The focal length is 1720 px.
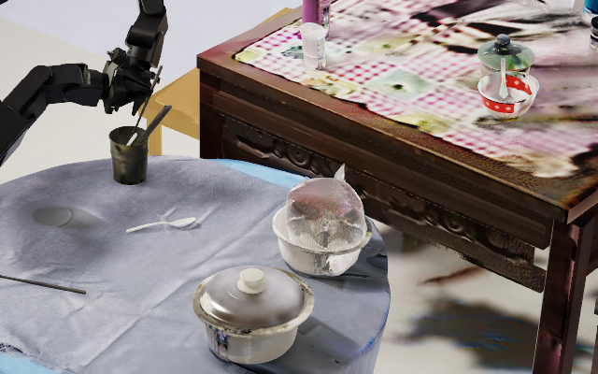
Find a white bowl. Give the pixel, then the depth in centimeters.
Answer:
(304, 261), 344.6 centimeters

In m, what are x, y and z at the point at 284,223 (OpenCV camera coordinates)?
(-0.030, 0.076, 3.539)

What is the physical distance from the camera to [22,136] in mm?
3476

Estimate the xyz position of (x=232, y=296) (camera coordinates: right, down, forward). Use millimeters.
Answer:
(-124, 204, 3191)

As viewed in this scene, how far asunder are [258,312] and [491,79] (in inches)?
33.40

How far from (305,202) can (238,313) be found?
355 mm

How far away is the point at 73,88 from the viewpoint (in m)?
3.560

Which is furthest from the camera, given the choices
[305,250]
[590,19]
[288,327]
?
[590,19]

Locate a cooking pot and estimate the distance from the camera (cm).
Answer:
[274, 348], 320.1 cm

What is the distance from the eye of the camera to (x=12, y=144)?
3.424 meters

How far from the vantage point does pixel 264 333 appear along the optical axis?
3137 mm

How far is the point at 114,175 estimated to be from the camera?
377.2 centimetres

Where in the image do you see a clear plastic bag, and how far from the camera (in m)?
(333,210), 3.411 m

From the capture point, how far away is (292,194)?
11.291 ft

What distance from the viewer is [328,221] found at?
339.8 centimetres

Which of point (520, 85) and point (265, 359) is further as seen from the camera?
point (520, 85)

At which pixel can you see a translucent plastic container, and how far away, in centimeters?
[314,37], 376.2 centimeters

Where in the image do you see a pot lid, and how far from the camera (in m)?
[249,296], 3.188 m

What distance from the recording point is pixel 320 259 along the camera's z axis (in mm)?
3432

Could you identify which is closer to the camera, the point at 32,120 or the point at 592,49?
the point at 32,120

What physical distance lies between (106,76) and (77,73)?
0.063 meters

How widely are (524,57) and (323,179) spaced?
562 millimetres
